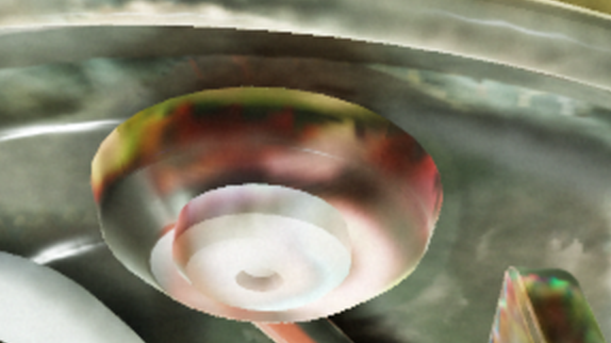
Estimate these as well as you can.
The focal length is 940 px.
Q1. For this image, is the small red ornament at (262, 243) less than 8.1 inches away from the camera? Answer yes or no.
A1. yes

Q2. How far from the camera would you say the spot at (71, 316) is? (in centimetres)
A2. about 16 centimetres

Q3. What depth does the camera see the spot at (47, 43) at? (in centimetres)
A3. about 11 centimetres

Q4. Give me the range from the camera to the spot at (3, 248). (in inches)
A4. about 6 inches

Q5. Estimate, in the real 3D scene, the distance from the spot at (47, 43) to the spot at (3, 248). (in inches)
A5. about 2 inches

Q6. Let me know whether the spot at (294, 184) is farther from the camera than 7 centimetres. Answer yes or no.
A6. yes

